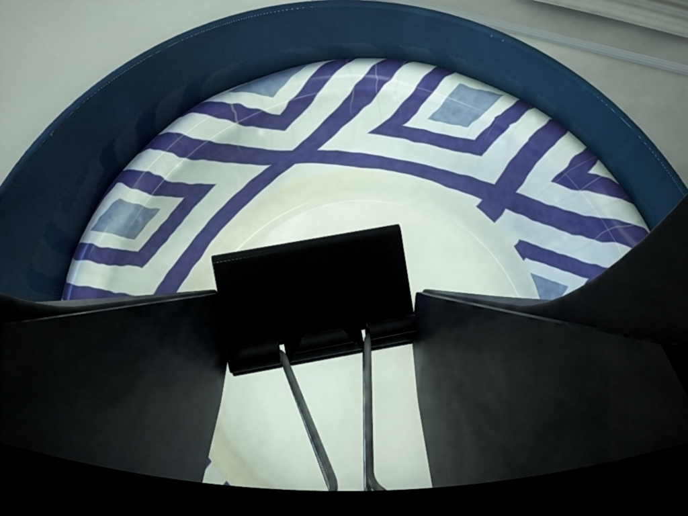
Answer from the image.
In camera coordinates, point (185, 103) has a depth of 18 cm.
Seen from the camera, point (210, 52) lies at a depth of 17 cm.
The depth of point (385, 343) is 12 cm.
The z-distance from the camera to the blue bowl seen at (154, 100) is 18 cm.
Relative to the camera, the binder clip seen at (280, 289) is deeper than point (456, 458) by 4 cm.
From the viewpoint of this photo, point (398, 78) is 18 cm away.
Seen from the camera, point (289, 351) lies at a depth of 12 cm.
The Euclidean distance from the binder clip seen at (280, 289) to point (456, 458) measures 5 cm.
